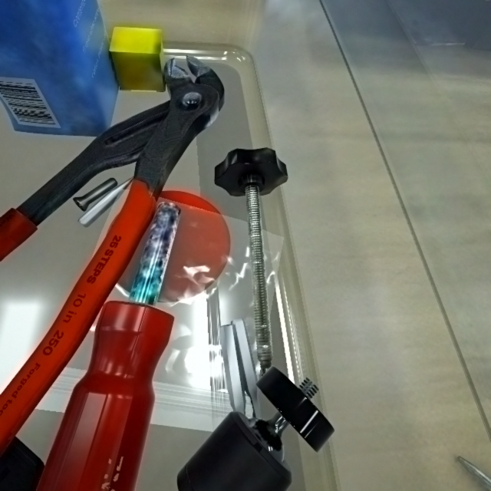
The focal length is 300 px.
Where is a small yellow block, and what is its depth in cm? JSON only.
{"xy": [132, 64], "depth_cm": 17.8}
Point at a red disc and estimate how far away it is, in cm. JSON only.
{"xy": [195, 199], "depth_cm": 15.6}
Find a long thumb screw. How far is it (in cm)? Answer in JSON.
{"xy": [261, 174], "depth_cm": 14.7}
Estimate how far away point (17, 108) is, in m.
0.16
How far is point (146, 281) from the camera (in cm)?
12.0
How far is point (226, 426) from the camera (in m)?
0.10
